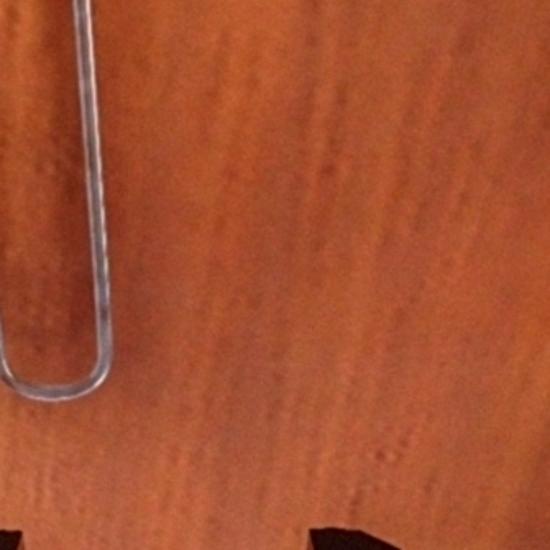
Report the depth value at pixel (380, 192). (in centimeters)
14.1 cm
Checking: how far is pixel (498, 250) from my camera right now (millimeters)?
149 mm
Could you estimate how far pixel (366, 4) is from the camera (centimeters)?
12.4 cm
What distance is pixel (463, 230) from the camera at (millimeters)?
146 mm
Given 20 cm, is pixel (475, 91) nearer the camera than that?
Yes
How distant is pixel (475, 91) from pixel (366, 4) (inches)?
0.7 in
